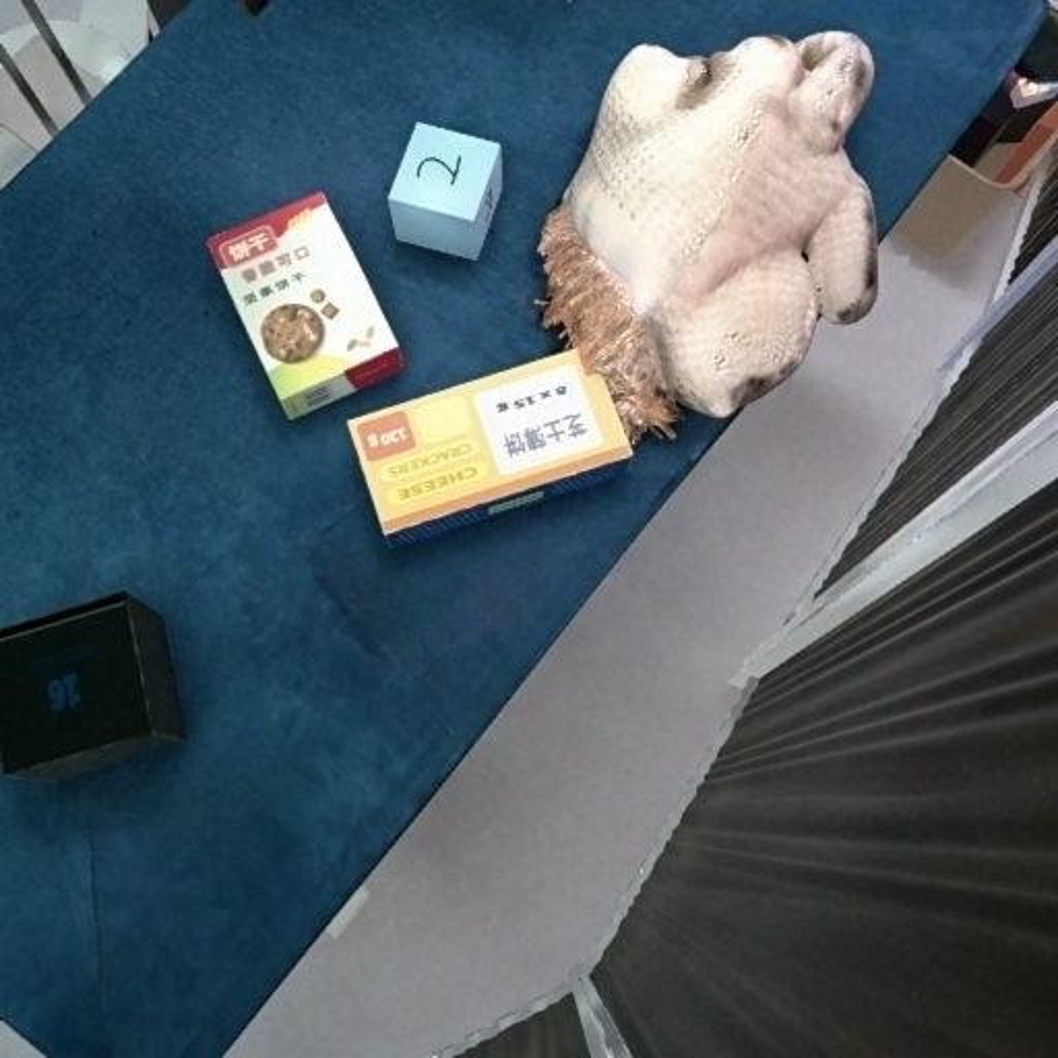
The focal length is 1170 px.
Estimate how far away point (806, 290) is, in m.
0.902
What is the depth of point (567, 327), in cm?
94.3
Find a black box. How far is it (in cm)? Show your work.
Position in the image: (83, 672)
Edges: (57, 611), (104, 766)
Size in the image = √((104 − 57)² + (766 − 611)²) = 162 px
Physical size ≈ 11.9 cm
Depth = focal length × physical size / size in the image = 1170 × 11.9 / 162 = 85.9 cm
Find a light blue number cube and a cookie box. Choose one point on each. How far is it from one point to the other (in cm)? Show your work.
Light blue number cube: at (447, 189), depth ≈ 91.5 cm
Cookie box: at (319, 360), depth ≈ 90.1 cm
Difference in the image plane ≈ 16.7 cm
Depth difference = 91.5 − 90.1 = 1.4 cm
Straight-line distance = √(difference in the image plane² + depth difference²) = √(16.7² + 1.4²) = 16.8 cm
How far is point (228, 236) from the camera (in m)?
0.926
